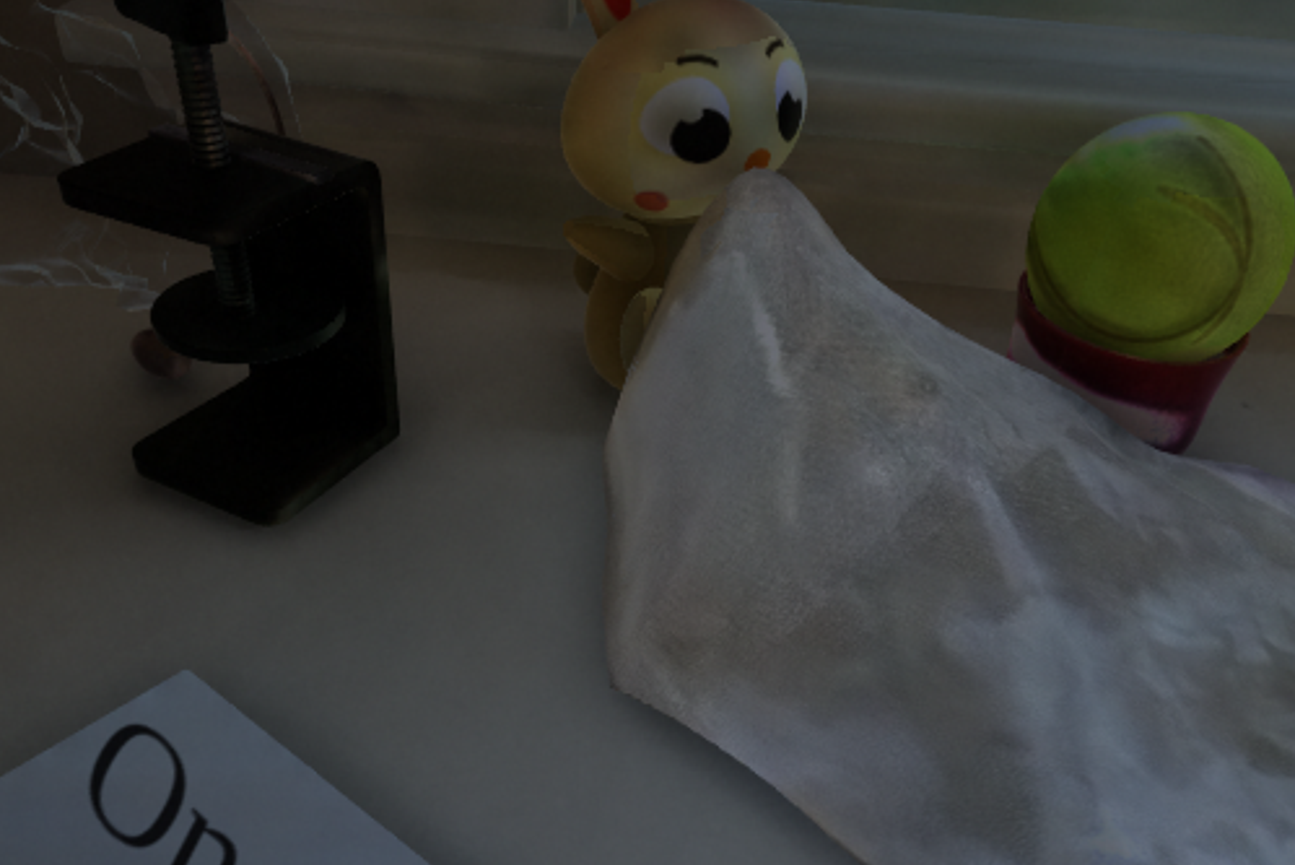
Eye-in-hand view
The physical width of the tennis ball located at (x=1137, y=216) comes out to 6 cm.
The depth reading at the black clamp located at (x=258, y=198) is 24 cm.
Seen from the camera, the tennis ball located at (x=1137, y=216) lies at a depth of 27 cm.
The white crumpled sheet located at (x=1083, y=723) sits 22 cm from the camera.
